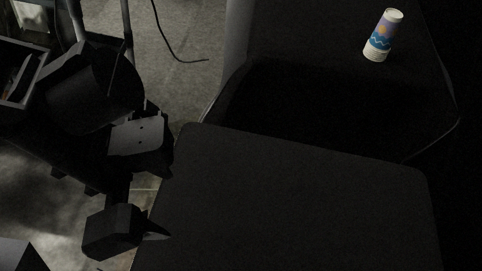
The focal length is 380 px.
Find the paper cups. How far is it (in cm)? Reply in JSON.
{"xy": [376, 47], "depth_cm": 112.2}
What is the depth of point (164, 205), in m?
0.741
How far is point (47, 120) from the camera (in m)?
0.328
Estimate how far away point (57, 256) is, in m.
1.437
